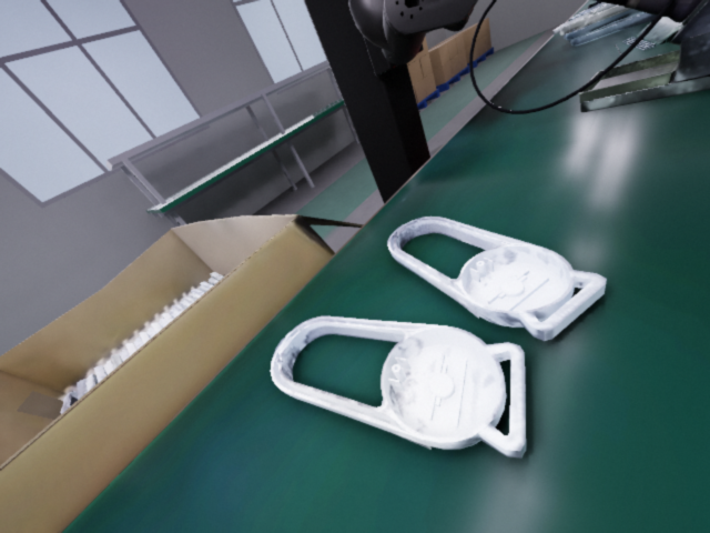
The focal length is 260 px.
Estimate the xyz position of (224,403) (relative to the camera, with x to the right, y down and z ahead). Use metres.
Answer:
(-0.105, 0.111, 0.209)

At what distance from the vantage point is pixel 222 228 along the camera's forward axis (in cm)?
57.7

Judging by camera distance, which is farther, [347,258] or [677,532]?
[347,258]

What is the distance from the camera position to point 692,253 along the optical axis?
148mm

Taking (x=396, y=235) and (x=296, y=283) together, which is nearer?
(x=396, y=235)

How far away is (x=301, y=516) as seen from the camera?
13.0cm

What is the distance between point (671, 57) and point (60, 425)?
728mm

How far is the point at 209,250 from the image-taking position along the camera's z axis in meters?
0.76

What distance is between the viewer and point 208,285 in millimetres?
762

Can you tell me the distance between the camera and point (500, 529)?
0.10m

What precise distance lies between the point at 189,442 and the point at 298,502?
0.368 feet

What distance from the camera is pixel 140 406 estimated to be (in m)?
0.23

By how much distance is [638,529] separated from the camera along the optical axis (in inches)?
3.45

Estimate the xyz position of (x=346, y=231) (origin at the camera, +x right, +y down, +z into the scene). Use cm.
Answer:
(-6.6, -27.7, 204.3)

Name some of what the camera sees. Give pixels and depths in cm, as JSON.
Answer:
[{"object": "black cord", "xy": [643, 33], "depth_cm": 27.4}]

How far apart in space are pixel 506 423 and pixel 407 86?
95.4cm

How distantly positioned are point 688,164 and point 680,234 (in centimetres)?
8.9

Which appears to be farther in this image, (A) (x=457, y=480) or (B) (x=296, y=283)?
(B) (x=296, y=283)
